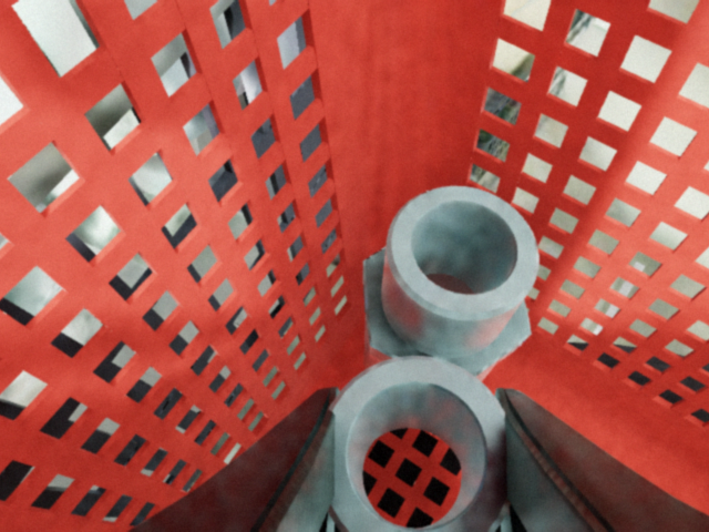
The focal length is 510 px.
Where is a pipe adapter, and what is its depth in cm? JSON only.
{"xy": [463, 406], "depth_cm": 6.6}
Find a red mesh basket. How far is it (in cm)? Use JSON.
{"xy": [418, 101], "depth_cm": 9.1}
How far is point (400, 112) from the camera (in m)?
0.092
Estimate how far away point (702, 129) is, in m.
0.069
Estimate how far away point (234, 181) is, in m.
0.149
